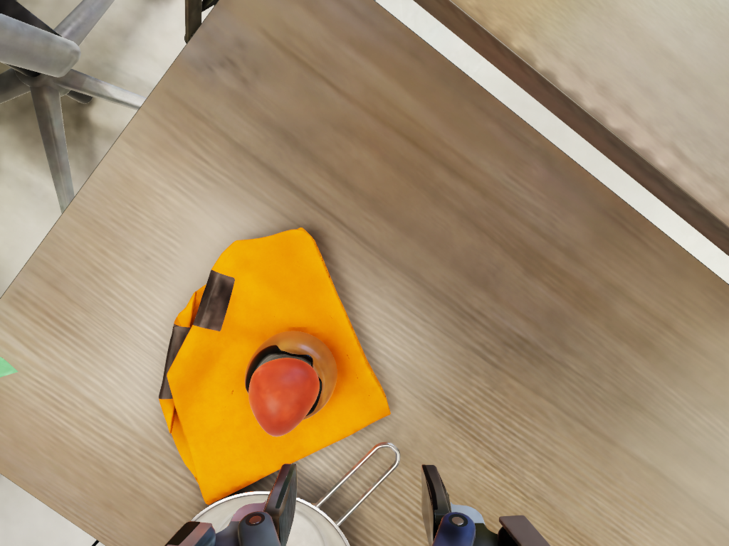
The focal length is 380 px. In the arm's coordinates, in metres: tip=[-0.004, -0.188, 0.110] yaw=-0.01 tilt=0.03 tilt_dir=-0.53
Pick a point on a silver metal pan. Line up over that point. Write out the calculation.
Silver metal pan: at (312, 520)
Going straight down, the gripper lands at: (358, 405)
Offset right in the picture ~ -0.036 m
Offset up in the picture ~ -0.094 m
Picture right, in the arm's axes = (cos(yaw), sin(yaw)) = (cos(-0.01), sin(-0.01)) = (1.000, -0.010)
Picture up, in the arm's axes = (-sin(yaw), cos(yaw)) = (0.010, 1.000)
Move = offset right * picture right + offset up * picture up = -0.036 * (1.000, -0.010) + (-0.094) * (0.010, 1.000) = (-0.037, -0.094) m
Target = tip + move = (-0.004, -0.188) + (-0.037, -0.094) = (-0.041, -0.282) m
Length of the move = sqrt((-0.037)**2 + (-0.094)**2) = 0.101 m
Lined up before moving (within 0.02 m)? 0.101 >= 0.02, so no
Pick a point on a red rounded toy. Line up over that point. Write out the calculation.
Red rounded toy: at (278, 393)
Going straight down, the gripper lands at: (358, 405)
Offset right in the picture ~ -0.045 m
Offset up in the picture ~ 0.033 m
Picture right, in the arm's axes = (cos(yaw), sin(yaw)) = (cos(-0.01), sin(-0.01)) = (1.000, -0.010)
Picture up, in the arm's axes = (-sin(yaw), cos(yaw)) = (0.010, 1.000)
Move = offset right * picture right + offset up * picture up = -0.045 * (1.000, -0.010) + 0.033 * (0.010, 1.000) = (-0.045, 0.033) m
Target = tip + move = (-0.004, -0.188) + (-0.045, 0.033) = (-0.049, -0.155) m
Length of the move = sqrt((-0.045)**2 + 0.033**2) = 0.056 m
Lined up before moving (within 0.02 m)? 0.056 >= 0.02, so no
